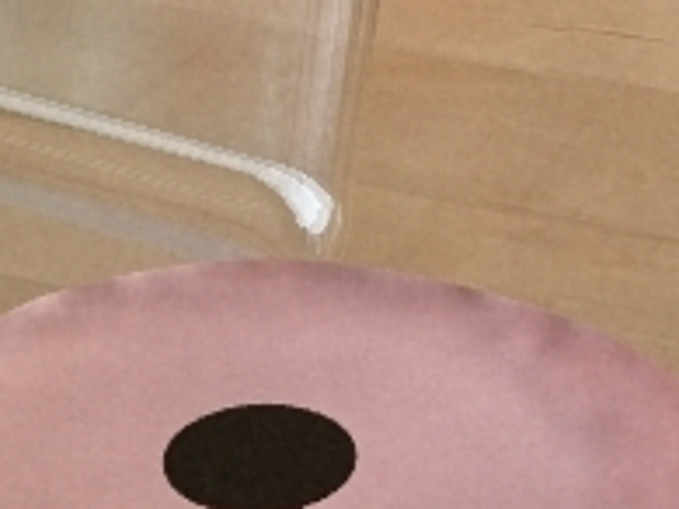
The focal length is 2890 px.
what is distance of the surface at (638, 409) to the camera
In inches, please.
9.8 inches.
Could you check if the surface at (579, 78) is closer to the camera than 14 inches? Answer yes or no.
No.
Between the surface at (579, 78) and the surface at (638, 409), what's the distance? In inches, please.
9.5 inches.
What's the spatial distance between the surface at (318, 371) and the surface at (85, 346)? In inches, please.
0.8 inches.
